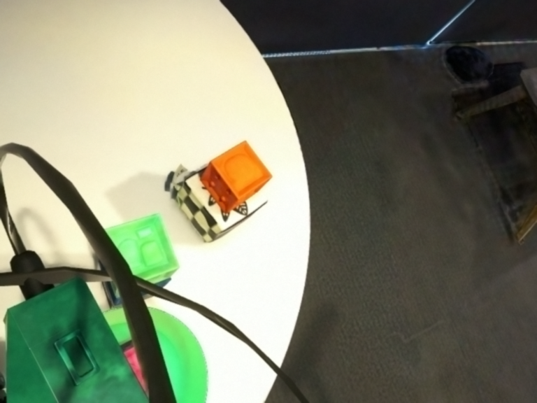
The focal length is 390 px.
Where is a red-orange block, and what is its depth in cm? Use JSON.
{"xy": [232, 179], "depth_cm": 43.2}
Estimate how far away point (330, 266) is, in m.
1.455
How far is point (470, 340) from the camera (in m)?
1.595
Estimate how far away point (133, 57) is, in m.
0.578
